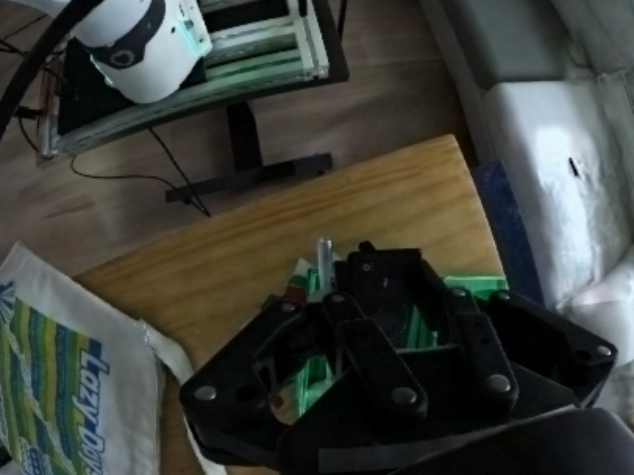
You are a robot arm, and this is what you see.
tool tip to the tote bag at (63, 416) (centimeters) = 34
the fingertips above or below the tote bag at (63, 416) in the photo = above
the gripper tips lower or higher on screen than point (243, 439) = higher
